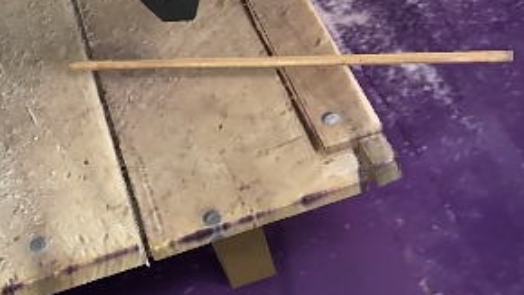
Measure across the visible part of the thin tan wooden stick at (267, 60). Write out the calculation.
Physical size ≈ 18.8 cm
Edge pixels: (69, 65), (512, 56)
Size in the image = sqrt((512 - 69)^2 + (65 - 56)^2) = 443 px
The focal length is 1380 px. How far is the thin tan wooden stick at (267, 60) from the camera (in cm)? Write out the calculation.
Depth = focal length * physical size / size in the image = 1380 * 18.8 / 443 = 58.6 cm
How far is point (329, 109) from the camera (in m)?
0.561
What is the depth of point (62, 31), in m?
0.644
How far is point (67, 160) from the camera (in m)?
0.579
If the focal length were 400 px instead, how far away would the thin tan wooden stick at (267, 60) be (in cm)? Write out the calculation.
Depth = focal length * physical size / size in the image = 400 * 18.8 / 443 = 17.0 cm
